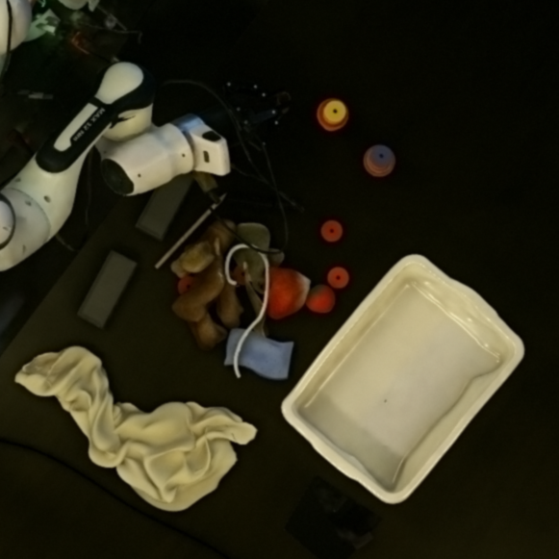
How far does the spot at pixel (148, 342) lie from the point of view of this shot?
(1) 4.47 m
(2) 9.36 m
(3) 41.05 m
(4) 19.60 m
1
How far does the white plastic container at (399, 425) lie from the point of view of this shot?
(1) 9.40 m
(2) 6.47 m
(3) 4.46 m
3
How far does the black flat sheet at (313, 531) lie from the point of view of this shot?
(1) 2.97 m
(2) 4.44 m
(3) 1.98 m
2
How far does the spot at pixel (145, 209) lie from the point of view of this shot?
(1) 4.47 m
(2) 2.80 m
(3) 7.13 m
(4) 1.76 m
1
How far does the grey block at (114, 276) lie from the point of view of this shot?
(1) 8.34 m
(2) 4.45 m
2
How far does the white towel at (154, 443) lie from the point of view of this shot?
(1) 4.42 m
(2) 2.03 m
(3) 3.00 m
1
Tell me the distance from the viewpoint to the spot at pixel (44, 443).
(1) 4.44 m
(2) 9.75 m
1
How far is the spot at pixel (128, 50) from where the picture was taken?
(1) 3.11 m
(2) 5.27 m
2
